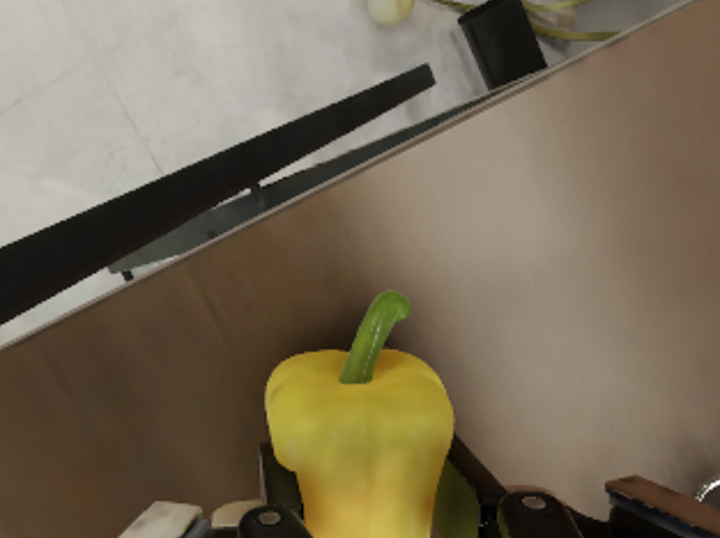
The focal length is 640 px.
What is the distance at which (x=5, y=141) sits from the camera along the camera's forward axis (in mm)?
789

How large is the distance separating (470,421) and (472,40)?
745mm

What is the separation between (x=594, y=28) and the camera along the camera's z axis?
3.099 ft

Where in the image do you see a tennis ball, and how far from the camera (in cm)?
(394, 3), 82.5 cm

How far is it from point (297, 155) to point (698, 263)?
36.0cm

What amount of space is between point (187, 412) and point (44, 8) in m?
0.80

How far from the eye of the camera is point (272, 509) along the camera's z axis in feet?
0.39

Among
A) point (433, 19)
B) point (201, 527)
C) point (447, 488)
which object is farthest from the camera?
point (433, 19)

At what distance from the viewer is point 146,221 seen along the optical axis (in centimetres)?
34.7

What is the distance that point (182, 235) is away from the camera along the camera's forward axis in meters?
0.60

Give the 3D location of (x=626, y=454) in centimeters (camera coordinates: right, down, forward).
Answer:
(7.7, 5.6, 20.5)

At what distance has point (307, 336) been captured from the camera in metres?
0.18

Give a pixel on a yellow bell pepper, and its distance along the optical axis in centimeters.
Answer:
[366,435], 14.3 centimeters

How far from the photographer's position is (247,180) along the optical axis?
0.45m

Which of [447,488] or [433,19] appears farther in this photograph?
[433,19]

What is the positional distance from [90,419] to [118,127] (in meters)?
0.73

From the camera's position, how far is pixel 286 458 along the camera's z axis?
143 mm

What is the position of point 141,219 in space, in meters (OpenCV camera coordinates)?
(-0.123, -0.027, 0.344)
